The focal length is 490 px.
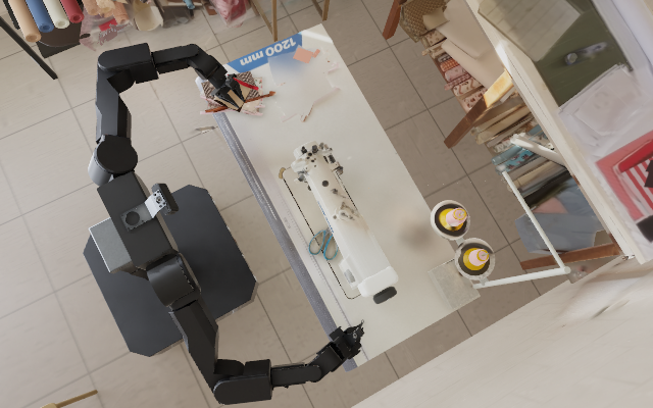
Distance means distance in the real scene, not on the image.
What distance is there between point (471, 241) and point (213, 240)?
117.2cm

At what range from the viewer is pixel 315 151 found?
155.7cm

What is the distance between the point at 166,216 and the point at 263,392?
1.079 m

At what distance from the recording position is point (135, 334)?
2.121m

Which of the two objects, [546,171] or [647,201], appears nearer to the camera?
[647,201]

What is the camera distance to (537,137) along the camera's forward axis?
238.4 centimetres

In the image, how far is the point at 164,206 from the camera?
137.0 cm

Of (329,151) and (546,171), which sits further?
(546,171)

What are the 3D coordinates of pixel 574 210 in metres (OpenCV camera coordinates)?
(1.124, 0.030, 2.236)

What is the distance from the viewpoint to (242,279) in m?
2.203

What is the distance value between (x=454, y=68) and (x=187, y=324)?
176.3 cm

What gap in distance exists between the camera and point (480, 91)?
7.915ft

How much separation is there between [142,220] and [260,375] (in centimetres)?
56.4

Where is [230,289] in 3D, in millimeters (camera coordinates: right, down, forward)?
(-427, 378, 2191)

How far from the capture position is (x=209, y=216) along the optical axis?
7.406ft

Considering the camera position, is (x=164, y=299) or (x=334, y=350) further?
(x=334, y=350)

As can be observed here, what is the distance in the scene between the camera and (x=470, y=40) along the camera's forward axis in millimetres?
2406
